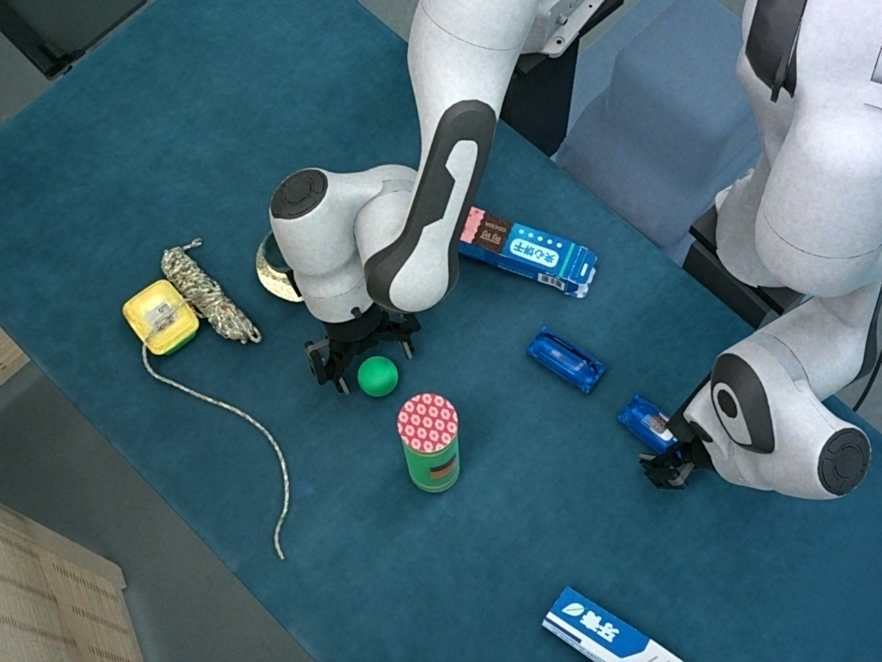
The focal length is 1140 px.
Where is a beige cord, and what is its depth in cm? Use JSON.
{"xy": [200, 396], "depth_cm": 151.3}
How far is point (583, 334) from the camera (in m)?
1.532
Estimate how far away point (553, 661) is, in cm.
138.3
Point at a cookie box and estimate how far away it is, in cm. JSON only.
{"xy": [498, 234], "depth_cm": 153.5}
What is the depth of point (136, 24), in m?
1.734
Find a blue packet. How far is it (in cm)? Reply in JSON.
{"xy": [548, 341], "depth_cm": 148.6}
